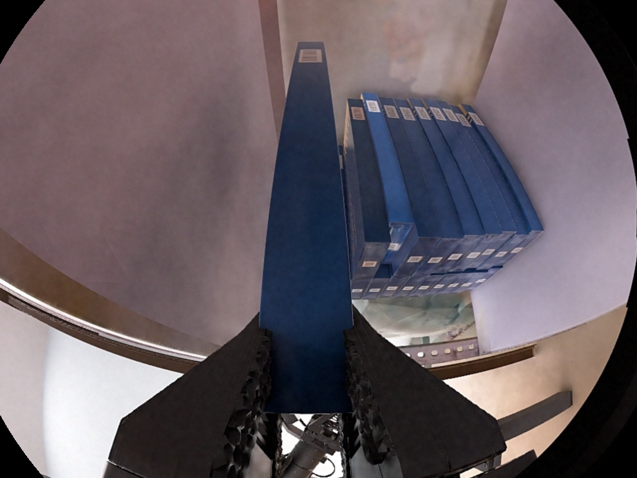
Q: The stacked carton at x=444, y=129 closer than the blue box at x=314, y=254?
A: No
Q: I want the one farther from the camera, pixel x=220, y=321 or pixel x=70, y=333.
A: Pixel x=70, y=333
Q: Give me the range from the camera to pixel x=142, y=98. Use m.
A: Around 0.088 meters
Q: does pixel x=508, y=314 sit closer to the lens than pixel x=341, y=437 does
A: No
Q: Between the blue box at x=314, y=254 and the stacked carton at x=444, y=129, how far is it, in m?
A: Around 0.347 meters
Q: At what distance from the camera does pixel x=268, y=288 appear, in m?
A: Around 0.071 meters
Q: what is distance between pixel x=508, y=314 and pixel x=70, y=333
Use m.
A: Around 1.119 meters
